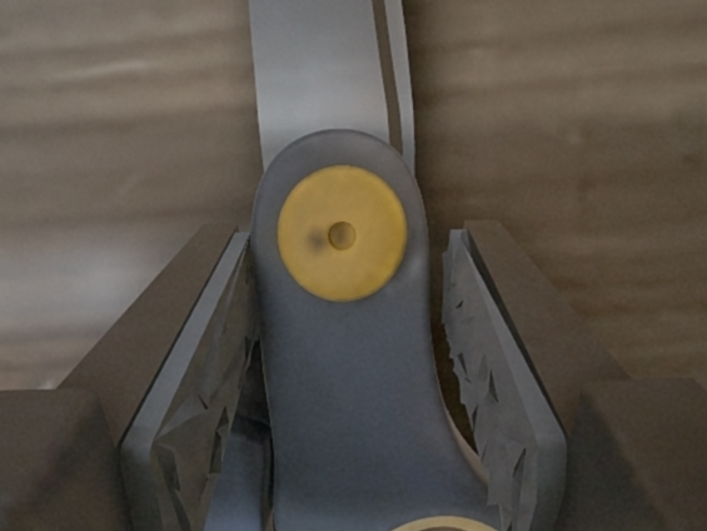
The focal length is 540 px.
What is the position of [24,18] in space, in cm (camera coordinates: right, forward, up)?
(-4.6, 7.8, 3.5)

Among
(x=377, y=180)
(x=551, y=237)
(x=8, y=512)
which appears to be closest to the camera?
(x=8, y=512)

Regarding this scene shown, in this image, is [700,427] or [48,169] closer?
[700,427]

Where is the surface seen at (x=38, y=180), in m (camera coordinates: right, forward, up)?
(-0.047, 0.082, 0.012)

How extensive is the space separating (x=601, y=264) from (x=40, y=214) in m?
0.087

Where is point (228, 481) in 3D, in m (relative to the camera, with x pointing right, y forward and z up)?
(-0.017, 0.073, -0.029)

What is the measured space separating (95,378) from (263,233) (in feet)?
0.095

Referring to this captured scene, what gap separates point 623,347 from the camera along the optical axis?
8.7cm

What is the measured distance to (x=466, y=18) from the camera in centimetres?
7.8

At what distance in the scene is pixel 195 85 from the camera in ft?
0.261

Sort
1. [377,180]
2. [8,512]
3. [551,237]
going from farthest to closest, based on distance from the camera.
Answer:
[551,237]
[377,180]
[8,512]

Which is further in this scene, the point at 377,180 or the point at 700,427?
the point at 377,180

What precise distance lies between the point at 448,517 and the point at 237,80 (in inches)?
2.70

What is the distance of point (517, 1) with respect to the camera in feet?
0.253

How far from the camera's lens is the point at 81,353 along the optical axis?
3.45 inches

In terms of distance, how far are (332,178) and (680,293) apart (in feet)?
0.201

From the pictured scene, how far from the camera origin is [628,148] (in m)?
0.081

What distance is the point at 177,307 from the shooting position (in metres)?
0.051

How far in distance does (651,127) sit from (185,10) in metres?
0.070

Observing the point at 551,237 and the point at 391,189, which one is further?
the point at 551,237

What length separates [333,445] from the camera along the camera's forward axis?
0.071m

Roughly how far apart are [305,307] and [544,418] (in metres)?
0.037

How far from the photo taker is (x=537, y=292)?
0.171 ft
